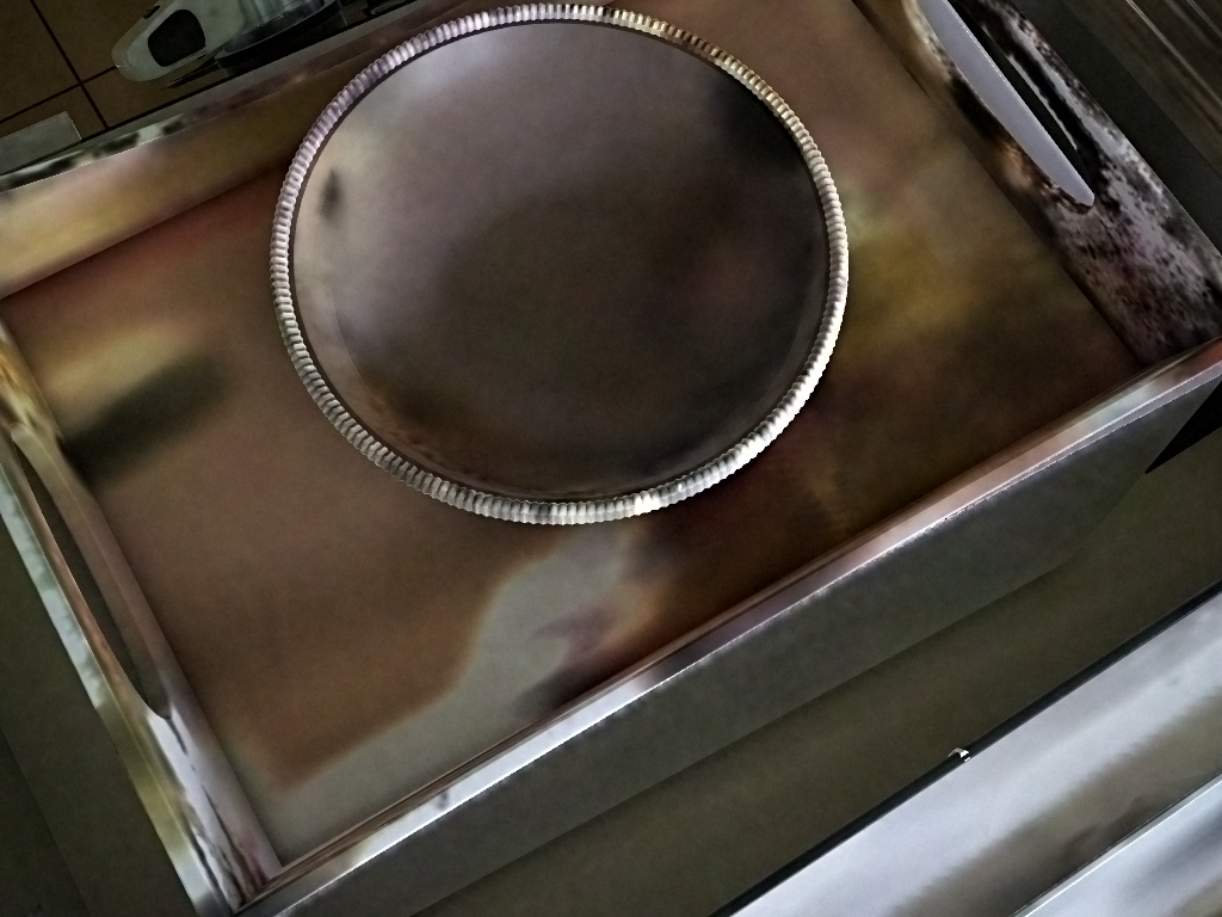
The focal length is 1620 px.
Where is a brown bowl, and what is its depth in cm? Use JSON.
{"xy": [624, 289], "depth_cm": 75.3}
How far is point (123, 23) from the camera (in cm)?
231.8
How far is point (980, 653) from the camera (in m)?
1.021
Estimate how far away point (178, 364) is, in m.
0.751
